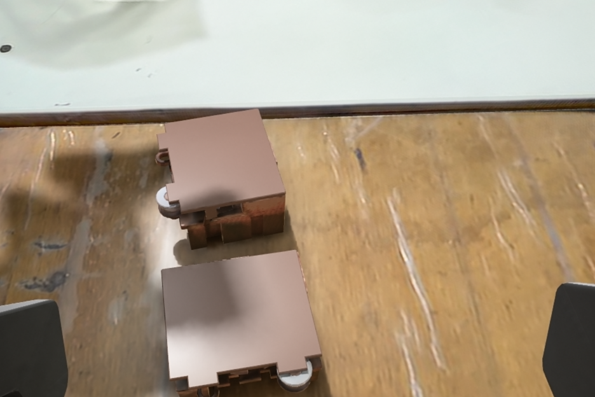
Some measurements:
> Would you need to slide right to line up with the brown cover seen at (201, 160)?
No.
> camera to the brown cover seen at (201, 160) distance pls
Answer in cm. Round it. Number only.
27
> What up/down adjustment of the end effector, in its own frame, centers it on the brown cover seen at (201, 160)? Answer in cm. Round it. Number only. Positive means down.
2
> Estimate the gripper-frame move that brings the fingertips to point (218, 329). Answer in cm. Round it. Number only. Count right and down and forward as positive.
(-2, 7, 12)
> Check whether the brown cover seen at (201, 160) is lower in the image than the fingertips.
No.
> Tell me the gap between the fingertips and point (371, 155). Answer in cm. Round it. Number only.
24
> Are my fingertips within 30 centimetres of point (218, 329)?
Yes.
